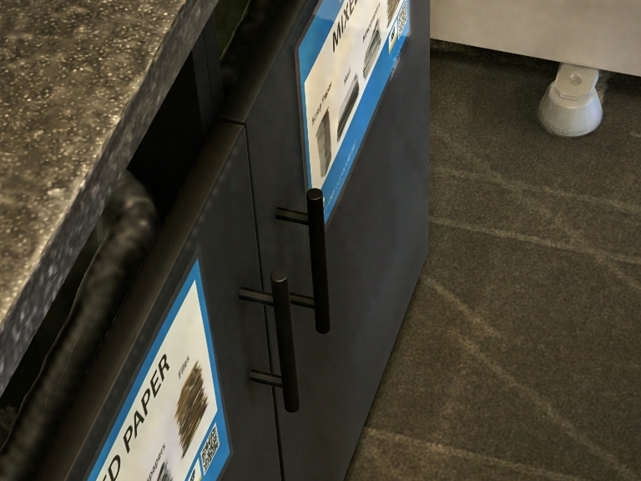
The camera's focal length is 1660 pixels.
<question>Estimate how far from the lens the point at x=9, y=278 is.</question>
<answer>0.77 m</answer>
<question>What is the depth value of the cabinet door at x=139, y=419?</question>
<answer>1.01 m</answer>
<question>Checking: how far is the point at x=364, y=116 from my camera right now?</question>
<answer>1.40 m</answer>
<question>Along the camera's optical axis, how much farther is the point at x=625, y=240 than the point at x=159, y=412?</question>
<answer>0.87 m</answer>
